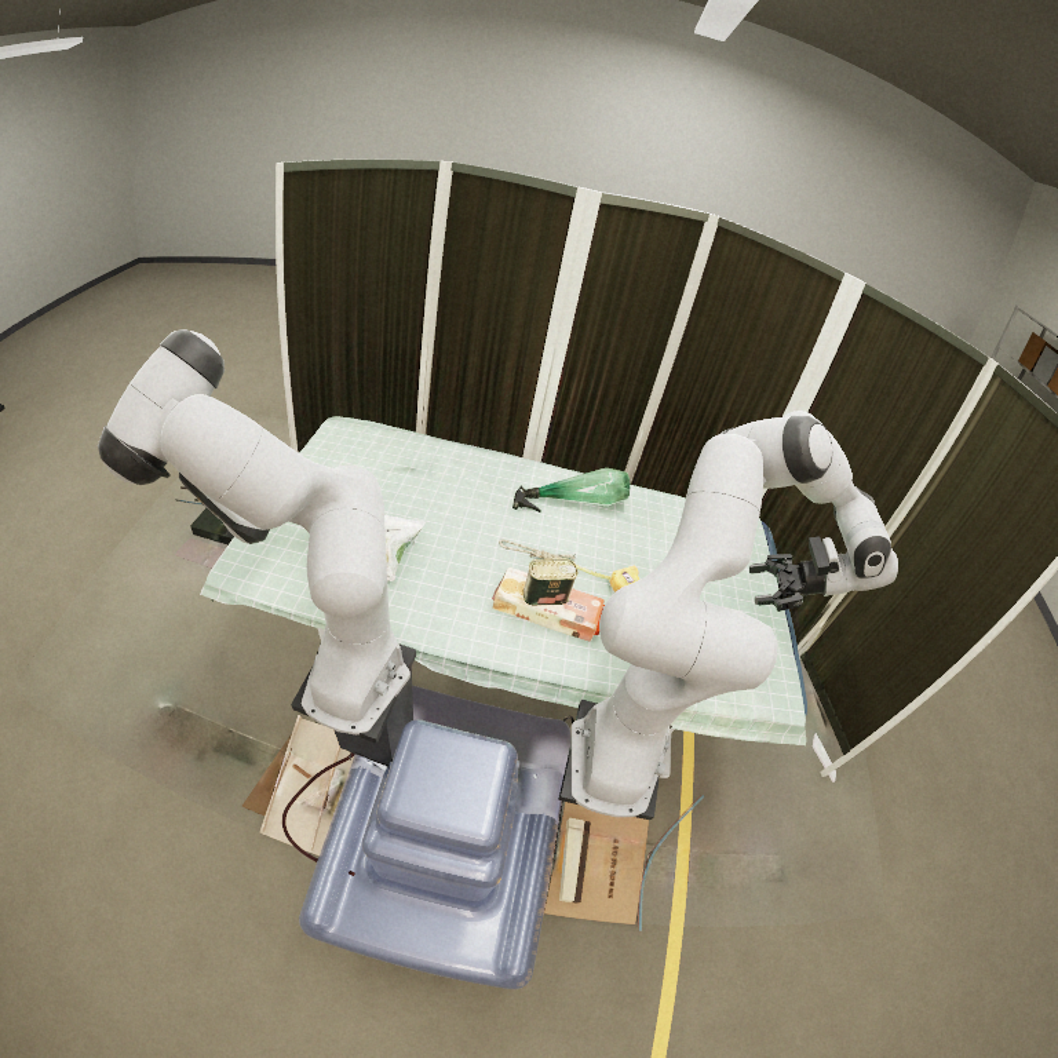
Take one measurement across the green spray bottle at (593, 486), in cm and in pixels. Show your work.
True span ≈ 23.9 cm
Edges: (540, 486), (630, 486)
Apparent span = 630 − 540 = 90 px
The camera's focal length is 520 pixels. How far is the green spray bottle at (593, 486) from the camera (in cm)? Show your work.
Depth = focal length × true span / apparent span = 520 × 23.9 / 90 = 138.1 cm
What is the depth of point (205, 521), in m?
2.010
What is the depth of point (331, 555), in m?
0.619
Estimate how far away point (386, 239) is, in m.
1.420
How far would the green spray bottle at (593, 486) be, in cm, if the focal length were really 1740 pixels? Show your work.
Depth = focal length × true span / apparent span = 1740 × 23.9 / 90 = 462.1 cm
